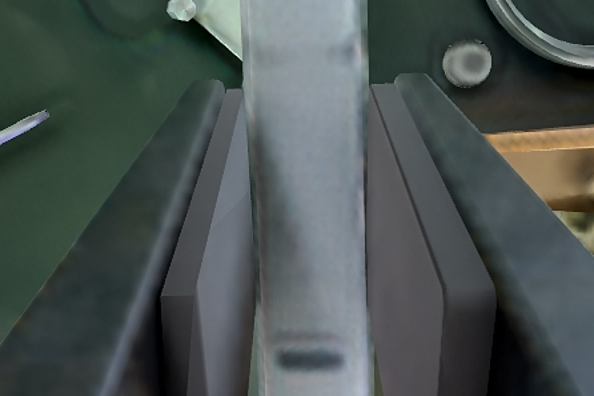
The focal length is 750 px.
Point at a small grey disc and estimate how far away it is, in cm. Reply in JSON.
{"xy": [469, 59], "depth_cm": 17.0}
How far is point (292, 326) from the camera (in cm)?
9.9
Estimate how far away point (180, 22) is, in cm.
17.1
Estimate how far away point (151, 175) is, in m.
0.060
